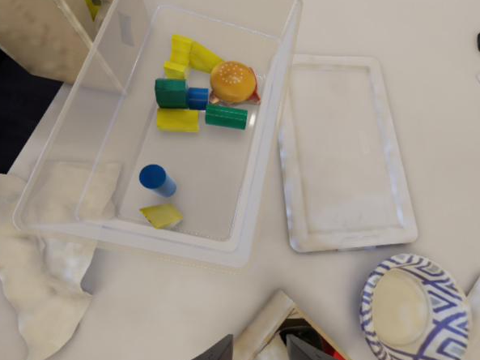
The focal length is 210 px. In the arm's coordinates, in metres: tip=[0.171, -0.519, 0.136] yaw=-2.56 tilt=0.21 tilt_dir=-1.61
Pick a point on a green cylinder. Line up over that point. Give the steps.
Green cylinder: at (214, 113)
Going straight down, the gripper lands at: (242, 292)
Error right in the image ≈ -0.044 m
Error up in the image ≈ 0.247 m
Image right, in the arm's axes = (cos(yaw), sin(yaw)) = (cos(-2.56), sin(-2.56)) = (-0.836, -0.549)
Image up, in the arm's axes = (-sin(yaw), cos(yaw)) = (0.549, -0.836)
Move = error right * image right + error up * image up = -0.044 * (-0.836, -0.549) + 0.247 * (0.549, -0.836) = (0.172, -0.182) m
Target = tip + move = (0.171, -0.519) + (0.172, -0.182) = (0.343, -0.701) m
Distance to move = sqrt(0.172^2 + (-0.182)^2) = 0.250 m
Lined up to begin with (within 0.02 m)? 0.250 >= 0.02, so no
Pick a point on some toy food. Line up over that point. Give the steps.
Toy food: at (255, 95)
Going straight down, the gripper lands at: (242, 292)
Error right in the image ≈ 0.018 m
Error up in the image ≈ 0.293 m
Image right, in the arm's axes = (cos(yaw), sin(yaw)) = (cos(-2.56), sin(-2.56)) = (-0.836, -0.549)
Image up, in the arm's axes = (-sin(yaw), cos(yaw)) = (0.549, -0.836)
Move = error right * image right + error up * image up = 0.018 * (-0.836, -0.549) + 0.293 * (0.549, -0.836) = (0.146, -0.255) m
Target = tip + move = (0.171, -0.519) + (0.146, -0.255) = (0.317, -0.774) m
Distance to move = sqrt(0.146^2 + (-0.255)^2) = 0.294 m
Lined up to begin with (within 0.02 m)? 0.294 >= 0.02, so no
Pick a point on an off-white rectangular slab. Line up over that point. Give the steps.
Off-white rectangular slab: at (345, 167)
Going straight down, the gripper lands at: (242, 292)
Error right in the image ≈ 0.165 m
Error up in the image ≈ 0.182 m
Image right, in the arm's axes = (cos(yaw), sin(yaw)) = (cos(-2.56), sin(-2.56)) = (-0.836, -0.549)
Image up, in the arm's axes = (-sin(yaw), cos(yaw)) = (0.549, -0.836)
Move = error right * image right + error up * image up = 0.165 * (-0.836, -0.549) + 0.182 * (0.549, -0.836) = (-0.038, -0.243) m
Target = tip + move = (0.171, -0.519) + (-0.038, -0.243) = (0.133, -0.762) m
Distance to move = sqrt((-0.038)^2 + (-0.243)^2) = 0.246 m
Lined up to begin with (within 0.02 m)? 0.246 >= 0.02, so no
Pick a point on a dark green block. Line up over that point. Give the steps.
Dark green block: at (176, 91)
Going straight down, the gripper lands at: (242, 292)
Error right in the image ≈ -0.097 m
Error up in the image ≈ 0.271 m
Image right, in the arm's axes = (cos(yaw), sin(yaw)) = (cos(-2.56), sin(-2.56)) = (-0.836, -0.549)
Image up, in the arm's axes = (-sin(yaw), cos(yaw)) = (0.549, -0.836)
Move = error right * image right + error up * image up = -0.097 * (-0.836, -0.549) + 0.271 * (0.549, -0.836) = (0.230, -0.173) m
Target = tip + move = (0.171, -0.519) + (0.230, -0.173) = (0.401, -0.692) m
Distance to move = sqrt(0.230^2 + (-0.173)^2) = 0.288 m
Lined up to begin with (within 0.02 m)? 0.288 >= 0.02, so no
